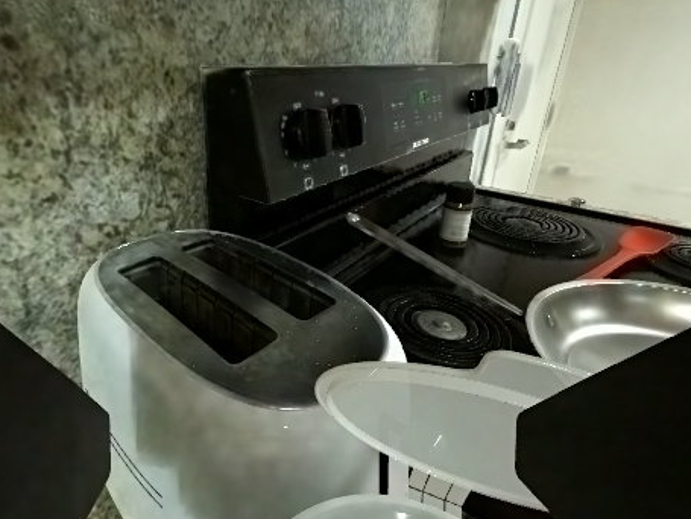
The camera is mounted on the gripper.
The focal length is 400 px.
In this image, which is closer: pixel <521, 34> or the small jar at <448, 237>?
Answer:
small jar at <448, 237>
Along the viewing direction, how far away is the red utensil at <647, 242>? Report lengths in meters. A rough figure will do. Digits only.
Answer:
0.78
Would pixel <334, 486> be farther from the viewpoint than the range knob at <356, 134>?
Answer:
No
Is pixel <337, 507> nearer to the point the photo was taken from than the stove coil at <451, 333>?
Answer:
Yes
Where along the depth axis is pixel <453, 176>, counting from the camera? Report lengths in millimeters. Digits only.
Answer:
941
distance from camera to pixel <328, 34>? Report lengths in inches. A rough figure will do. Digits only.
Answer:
21
